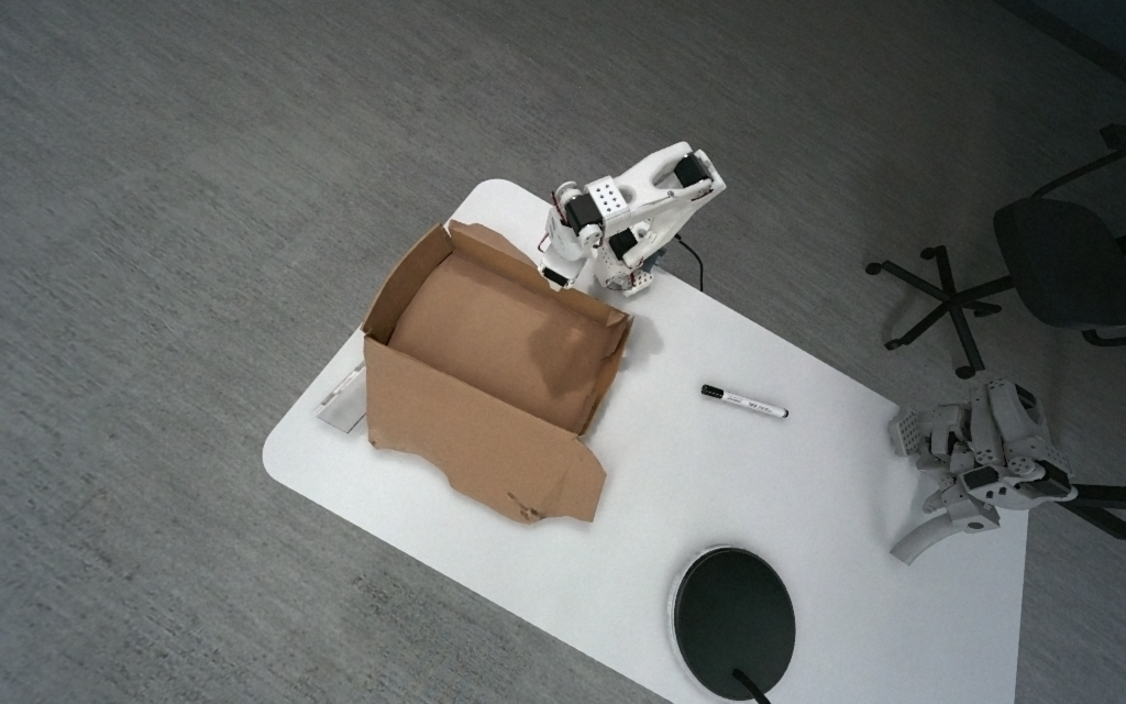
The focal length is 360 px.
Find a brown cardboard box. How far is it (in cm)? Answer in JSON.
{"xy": [495, 387], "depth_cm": 52.4}
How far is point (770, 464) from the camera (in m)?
0.568
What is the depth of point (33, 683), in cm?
88.3
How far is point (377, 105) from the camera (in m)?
1.487
